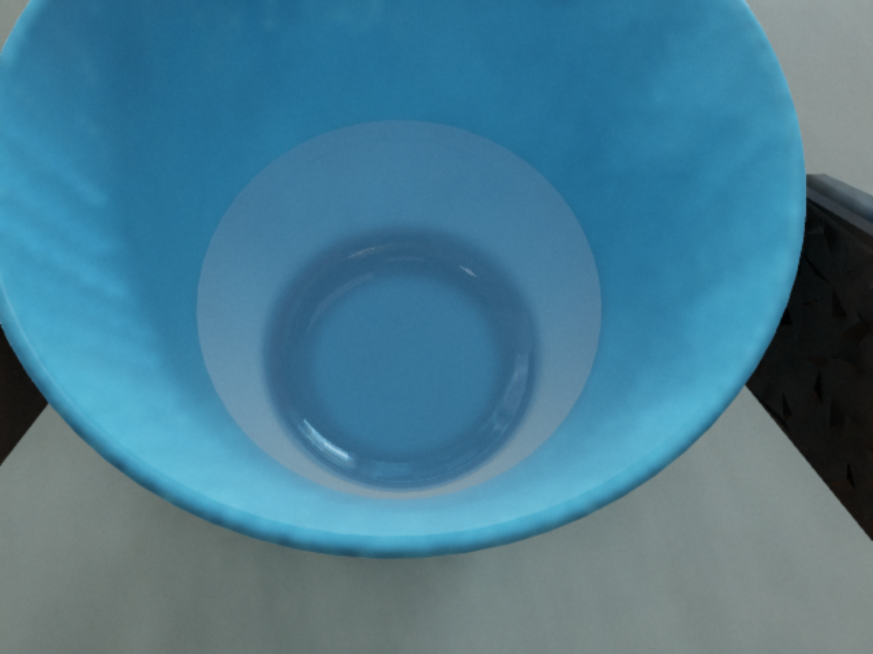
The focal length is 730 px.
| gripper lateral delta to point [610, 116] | 1 inch to the right |
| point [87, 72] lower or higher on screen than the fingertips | Higher |
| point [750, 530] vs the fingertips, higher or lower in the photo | Lower |
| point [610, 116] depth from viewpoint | 4 inches |
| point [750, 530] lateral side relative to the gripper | Right |
